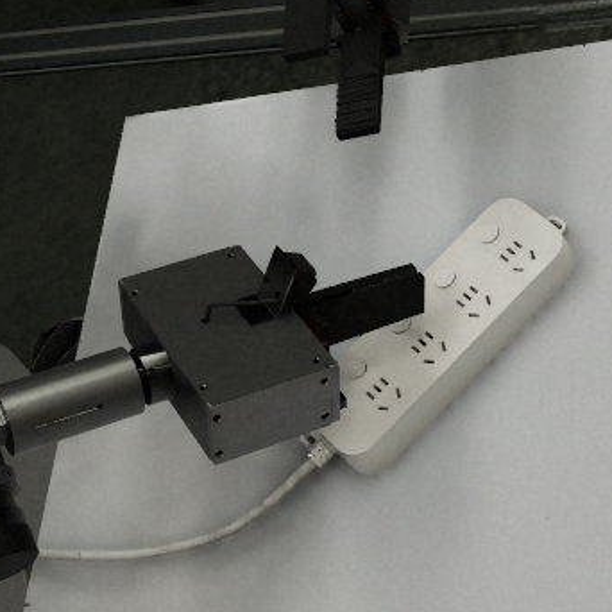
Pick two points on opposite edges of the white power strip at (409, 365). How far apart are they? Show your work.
True size ≈ 22.4 cm
Edges: (315, 461), (556, 216)
Size in the image = √((556 − 315)² + (461 − 216)²) = 344 px
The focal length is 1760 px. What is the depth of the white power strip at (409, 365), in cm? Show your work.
Distance from the camera = focal length × true size ÷ size in the image = 1760 × 22.4 ÷ 344 = 114.6 cm
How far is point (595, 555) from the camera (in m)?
1.06
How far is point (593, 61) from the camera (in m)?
1.26
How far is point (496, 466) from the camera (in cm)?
111.3
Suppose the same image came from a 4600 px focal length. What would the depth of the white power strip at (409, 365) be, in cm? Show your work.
Distance from the camera = focal length × true size ÷ size in the image = 4600 × 22.4 ÷ 344 = 299.5 cm
